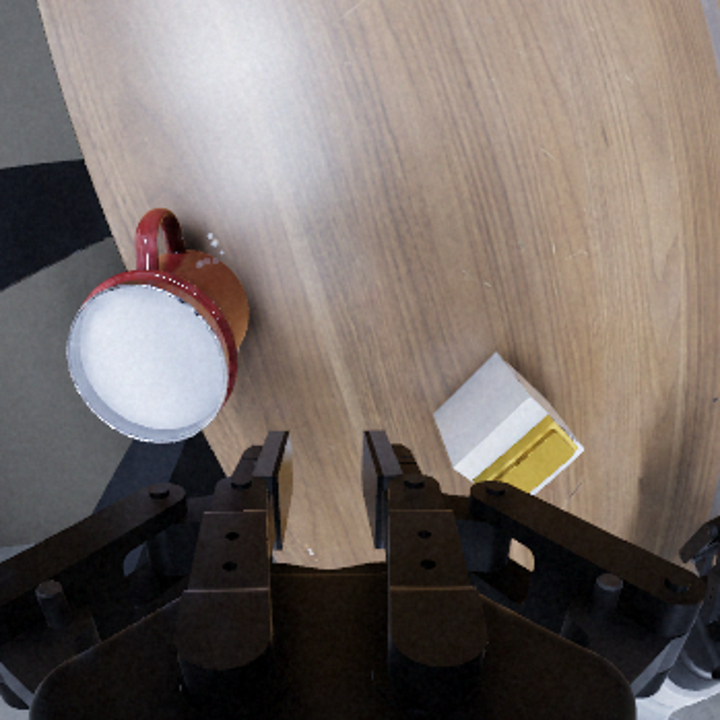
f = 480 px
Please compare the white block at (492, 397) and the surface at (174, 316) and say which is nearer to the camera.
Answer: surface at (174, 316)
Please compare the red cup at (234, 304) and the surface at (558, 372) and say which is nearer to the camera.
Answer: red cup at (234, 304)
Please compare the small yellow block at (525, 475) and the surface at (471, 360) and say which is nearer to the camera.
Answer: small yellow block at (525, 475)
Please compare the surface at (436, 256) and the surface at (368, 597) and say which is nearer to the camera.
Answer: surface at (368, 597)
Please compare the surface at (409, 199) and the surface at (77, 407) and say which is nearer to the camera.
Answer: surface at (409, 199)
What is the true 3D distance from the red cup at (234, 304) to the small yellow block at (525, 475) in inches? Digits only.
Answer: 8.0
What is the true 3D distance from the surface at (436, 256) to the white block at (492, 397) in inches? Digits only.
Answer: 3.8
